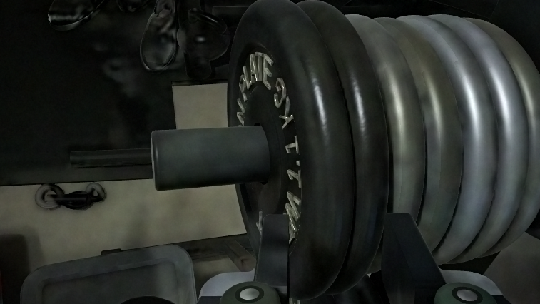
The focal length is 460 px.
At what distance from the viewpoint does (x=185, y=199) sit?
4.190 feet

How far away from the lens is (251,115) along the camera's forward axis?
0.215m

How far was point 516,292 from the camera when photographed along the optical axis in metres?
1.350

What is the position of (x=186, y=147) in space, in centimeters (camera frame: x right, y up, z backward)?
(-3.4, 0.2, -18.9)

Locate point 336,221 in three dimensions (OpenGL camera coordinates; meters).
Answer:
(0.022, -0.023, -0.152)

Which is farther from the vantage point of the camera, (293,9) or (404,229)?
(293,9)

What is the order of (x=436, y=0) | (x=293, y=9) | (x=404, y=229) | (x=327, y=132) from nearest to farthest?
1. (x=404, y=229)
2. (x=327, y=132)
3. (x=293, y=9)
4. (x=436, y=0)

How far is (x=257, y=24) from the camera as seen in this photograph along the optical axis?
189 millimetres

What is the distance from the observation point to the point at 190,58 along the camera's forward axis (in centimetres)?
139.7

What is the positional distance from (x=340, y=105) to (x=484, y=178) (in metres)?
0.068

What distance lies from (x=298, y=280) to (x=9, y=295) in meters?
1.130

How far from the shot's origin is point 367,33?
183 mm

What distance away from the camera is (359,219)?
0.159m

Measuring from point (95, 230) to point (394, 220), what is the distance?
3.879ft

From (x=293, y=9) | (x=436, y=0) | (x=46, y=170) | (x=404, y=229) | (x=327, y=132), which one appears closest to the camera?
(x=404, y=229)

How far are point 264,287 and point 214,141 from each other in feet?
0.348

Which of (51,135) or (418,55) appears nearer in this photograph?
(418,55)

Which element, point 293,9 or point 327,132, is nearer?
point 327,132

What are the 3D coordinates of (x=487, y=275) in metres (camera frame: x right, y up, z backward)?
(0.658, -0.374, -1.357)

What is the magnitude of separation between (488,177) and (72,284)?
76.2 centimetres

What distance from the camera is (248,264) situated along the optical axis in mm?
909

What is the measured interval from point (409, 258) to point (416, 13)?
187.3cm

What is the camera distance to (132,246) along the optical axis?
119.3 cm
